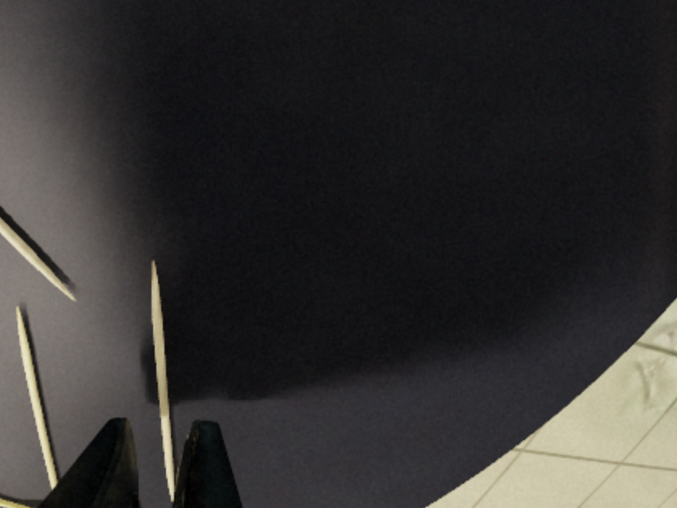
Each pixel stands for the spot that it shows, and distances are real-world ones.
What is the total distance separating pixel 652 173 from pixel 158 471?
0.356 feet

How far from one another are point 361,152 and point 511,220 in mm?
27

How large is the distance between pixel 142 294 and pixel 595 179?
0.074 meters

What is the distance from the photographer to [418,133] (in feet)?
0.278

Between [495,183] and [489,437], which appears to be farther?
[489,437]

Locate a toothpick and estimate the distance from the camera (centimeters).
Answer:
(155, 303), 9.1 centimeters

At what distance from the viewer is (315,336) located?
0.334 feet

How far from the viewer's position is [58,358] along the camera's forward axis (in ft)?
0.317

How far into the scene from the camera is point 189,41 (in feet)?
0.240

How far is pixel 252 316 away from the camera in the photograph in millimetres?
98

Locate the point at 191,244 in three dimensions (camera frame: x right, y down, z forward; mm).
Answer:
(-22, -2, 89)

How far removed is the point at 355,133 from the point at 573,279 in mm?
48

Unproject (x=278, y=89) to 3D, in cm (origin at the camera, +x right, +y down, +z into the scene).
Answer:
(-0.7, -2.2, 7.9)

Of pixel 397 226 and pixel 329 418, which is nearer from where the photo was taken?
pixel 397 226

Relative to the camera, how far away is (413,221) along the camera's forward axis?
0.304ft

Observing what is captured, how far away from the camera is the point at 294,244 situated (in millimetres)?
92

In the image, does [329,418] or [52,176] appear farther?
[329,418]

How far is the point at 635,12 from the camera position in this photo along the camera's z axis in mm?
79
